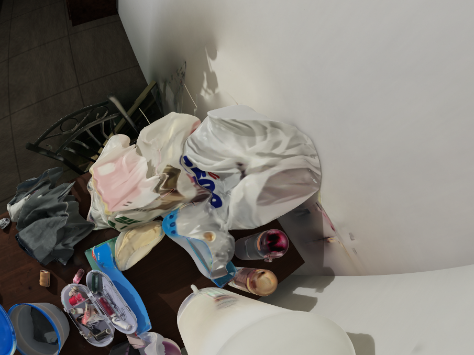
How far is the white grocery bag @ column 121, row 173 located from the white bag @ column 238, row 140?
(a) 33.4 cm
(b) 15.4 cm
(a) 33.4 cm
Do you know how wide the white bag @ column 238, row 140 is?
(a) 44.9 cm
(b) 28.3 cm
(b) 28.3 cm
